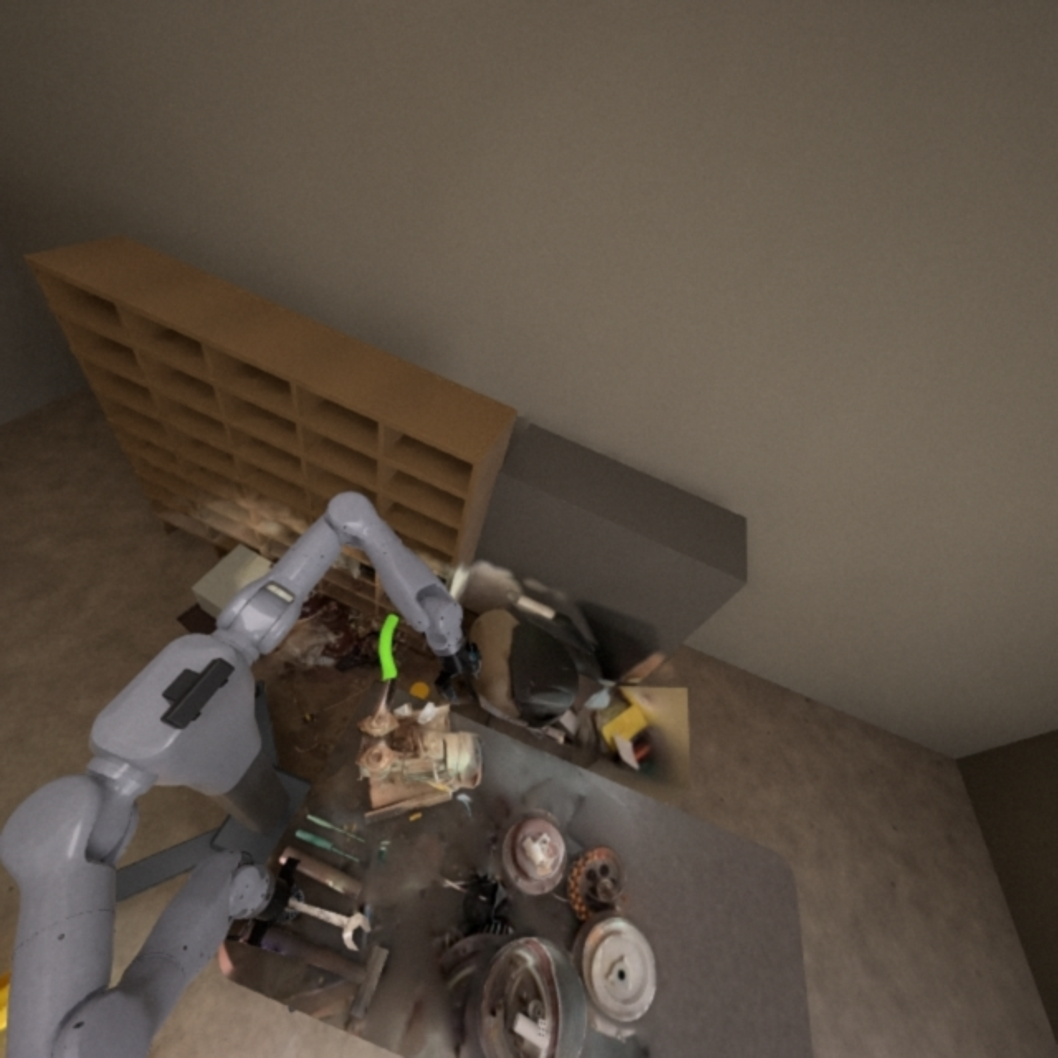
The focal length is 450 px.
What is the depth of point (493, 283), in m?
1.662
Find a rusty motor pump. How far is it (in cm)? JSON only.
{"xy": [427, 772], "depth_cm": 112.6}
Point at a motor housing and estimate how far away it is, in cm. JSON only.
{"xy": [615, 962], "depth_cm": 106.3}
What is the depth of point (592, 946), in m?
1.065
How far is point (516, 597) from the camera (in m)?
1.797
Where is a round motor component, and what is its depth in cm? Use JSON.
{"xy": [602, 886], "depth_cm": 115.7}
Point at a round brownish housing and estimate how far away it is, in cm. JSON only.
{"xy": [528, 870], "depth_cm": 111.8}
